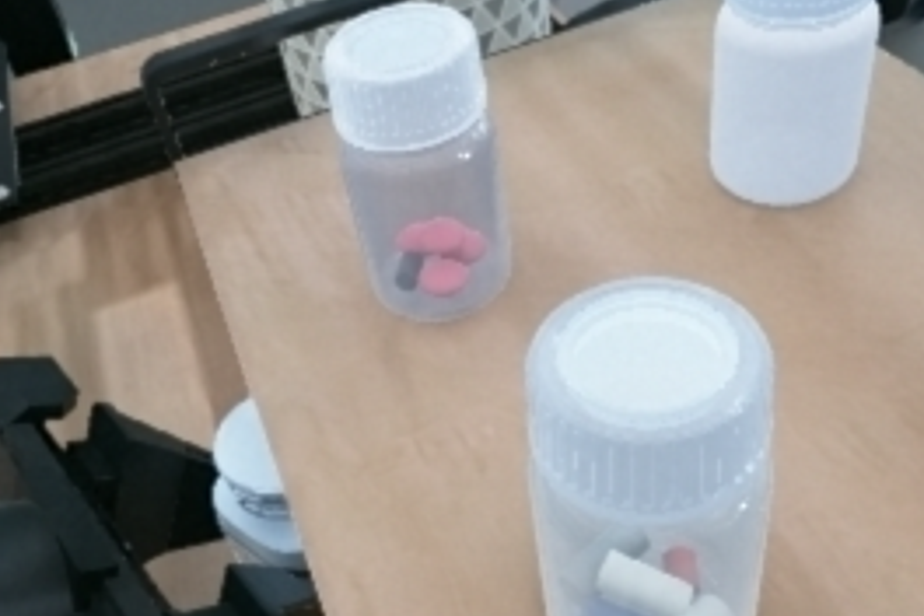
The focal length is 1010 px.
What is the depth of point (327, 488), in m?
0.204
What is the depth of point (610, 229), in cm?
24.6
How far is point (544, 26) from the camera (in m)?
0.481
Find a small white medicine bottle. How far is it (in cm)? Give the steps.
Location: (775, 113)
Edges: (794, 25), (794, 202)
Size in pixels = 202 - 25 = 177 px
True size ≈ 4.1 cm
Depth = focal length * true size / size in pixels = 1010 * 4.1 / 177 = 23.4 cm
